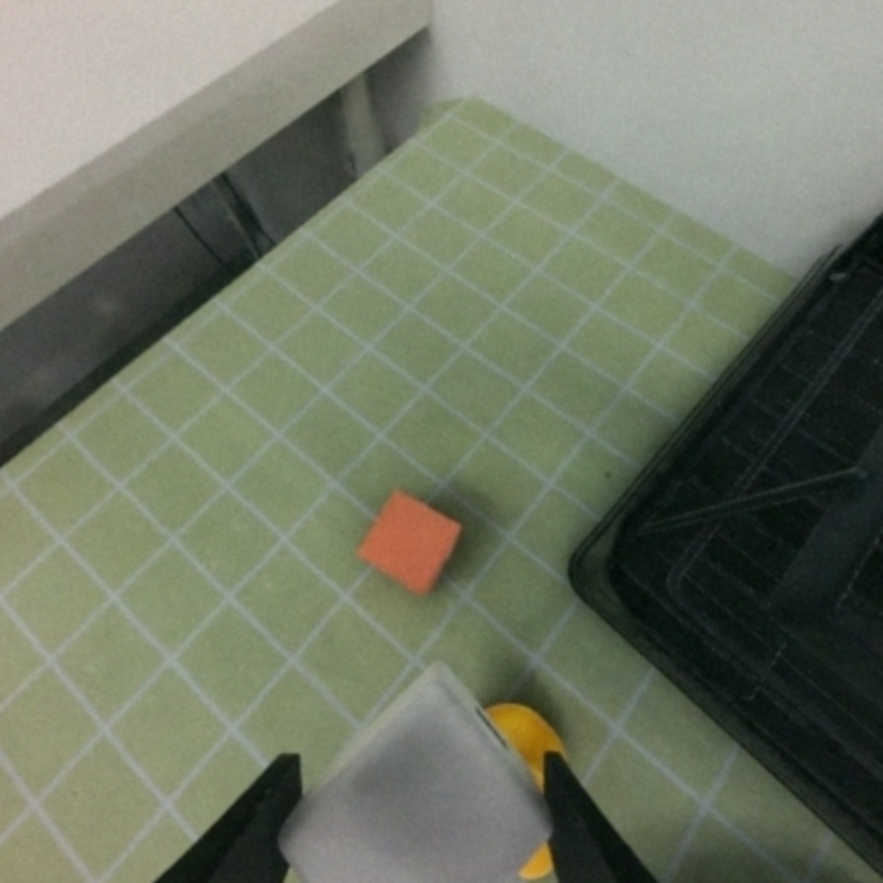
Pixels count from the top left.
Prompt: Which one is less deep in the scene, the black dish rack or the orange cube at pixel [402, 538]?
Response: orange cube

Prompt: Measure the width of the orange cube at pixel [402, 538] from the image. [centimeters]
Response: 3.6

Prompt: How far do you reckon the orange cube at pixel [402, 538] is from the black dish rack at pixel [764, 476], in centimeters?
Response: 19.4

